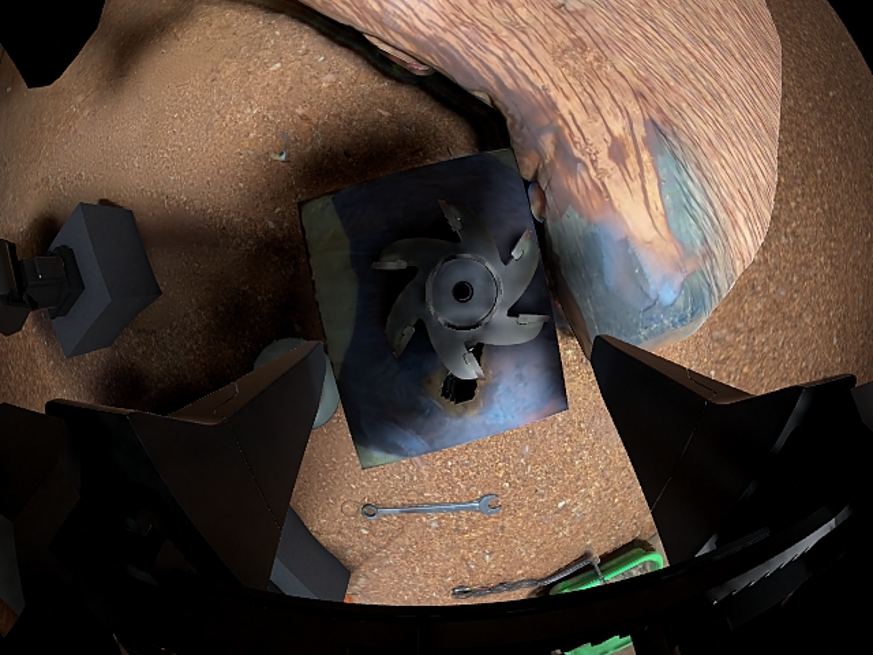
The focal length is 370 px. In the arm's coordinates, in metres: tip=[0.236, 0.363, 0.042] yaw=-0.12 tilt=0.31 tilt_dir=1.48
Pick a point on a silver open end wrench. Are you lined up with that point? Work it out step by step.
Silver open end wrench: pixel (453, 508)
Where the gripper would land: (454, 331)
Offset right in the image ≈ 0.011 m
Offset up in the image ≈ -0.259 m
Image right, in the arm's axes = (cos(yaw), sin(yaw)) = (cos(-0.12), sin(-0.12)) = (0.993, -0.120)
Image up, in the arm's axes = (-sin(yaw), cos(yaw)) = (0.120, 0.993)
Move = offset right · image right + offset up · image up = 0.011 · (0.993, -0.120) + (-0.259) · (0.120, 0.993) = (-0.020, -0.259) m
Target = tip + move = (0.236, 0.363) + (-0.020, -0.259) = (0.216, 0.104) m
Length of the move = √((-0.020)² + (-0.259)²) = 0.260 m
Lined up (within 0.02 m)? 0.260 ≥ 0.02, so no
